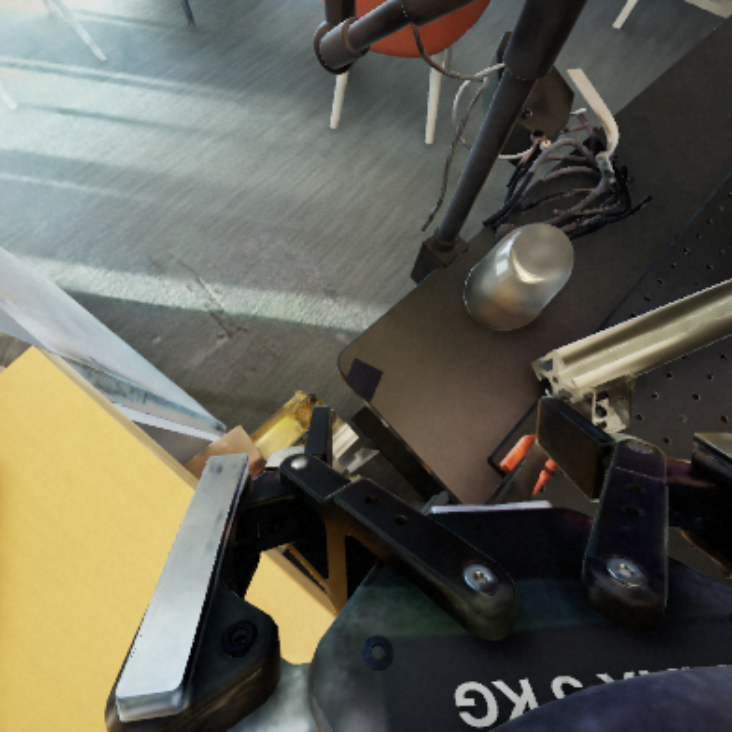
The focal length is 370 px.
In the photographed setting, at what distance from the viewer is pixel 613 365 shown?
0.911 feet

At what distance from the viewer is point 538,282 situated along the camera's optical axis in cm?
28.1

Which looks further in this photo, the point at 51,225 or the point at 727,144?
the point at 51,225

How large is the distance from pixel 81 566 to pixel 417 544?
0.334 metres

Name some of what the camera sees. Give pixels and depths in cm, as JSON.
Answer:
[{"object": "metal container", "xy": [525, 279], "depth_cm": 28.1}]

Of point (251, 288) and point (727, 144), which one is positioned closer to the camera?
point (727, 144)

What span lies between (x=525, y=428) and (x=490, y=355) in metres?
0.066

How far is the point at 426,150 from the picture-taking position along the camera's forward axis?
1.346m

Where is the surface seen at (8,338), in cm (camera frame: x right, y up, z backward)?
(-33.3, 3.1, -33.4)

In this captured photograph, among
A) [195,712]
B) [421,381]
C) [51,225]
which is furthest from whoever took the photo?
[51,225]

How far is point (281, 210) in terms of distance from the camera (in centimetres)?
123.0

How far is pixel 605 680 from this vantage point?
0.061m

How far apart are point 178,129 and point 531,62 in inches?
61.86

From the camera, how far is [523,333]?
0.335 m

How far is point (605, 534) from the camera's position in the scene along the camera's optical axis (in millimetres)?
78

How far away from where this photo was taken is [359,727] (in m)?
0.057

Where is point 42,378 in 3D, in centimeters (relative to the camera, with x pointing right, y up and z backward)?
(-28.9, -0.4, -32.5)

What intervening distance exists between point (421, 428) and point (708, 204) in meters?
0.386
